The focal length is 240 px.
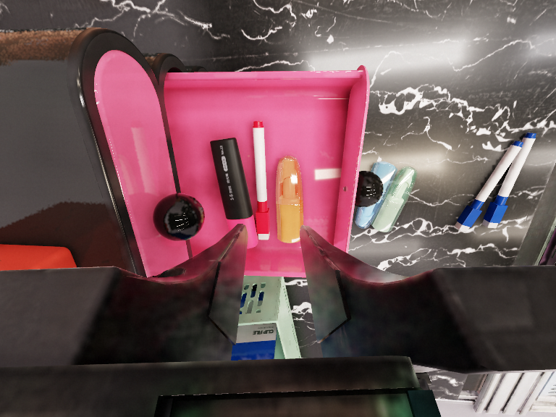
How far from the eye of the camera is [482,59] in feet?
0.767

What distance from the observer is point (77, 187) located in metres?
0.111

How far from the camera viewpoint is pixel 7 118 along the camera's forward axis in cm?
10.0

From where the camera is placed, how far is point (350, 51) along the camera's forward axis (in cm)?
23.8

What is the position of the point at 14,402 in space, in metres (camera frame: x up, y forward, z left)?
(-0.020, 0.024, 0.027)

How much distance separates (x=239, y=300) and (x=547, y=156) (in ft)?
1.217

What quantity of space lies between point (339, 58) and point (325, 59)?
1.4 cm

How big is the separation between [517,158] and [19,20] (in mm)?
553

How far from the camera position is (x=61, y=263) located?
4.75 inches

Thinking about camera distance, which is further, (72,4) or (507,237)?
(507,237)

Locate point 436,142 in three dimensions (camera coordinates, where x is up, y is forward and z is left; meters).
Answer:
(0.074, 0.268, -0.181)

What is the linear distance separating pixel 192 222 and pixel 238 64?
7.59 inches

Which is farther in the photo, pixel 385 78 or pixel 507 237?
pixel 507 237

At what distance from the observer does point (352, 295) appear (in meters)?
0.068

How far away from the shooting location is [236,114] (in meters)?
0.203

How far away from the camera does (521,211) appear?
0.966 feet

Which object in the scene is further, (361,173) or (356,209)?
(356,209)

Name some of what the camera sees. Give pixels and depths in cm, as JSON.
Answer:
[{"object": "light green highlighter", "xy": [390, 208], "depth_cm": 28.9}, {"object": "orange highlighter", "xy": [286, 216], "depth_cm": 22.5}, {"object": "white marker", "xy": [260, 171], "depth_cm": 21.2}]
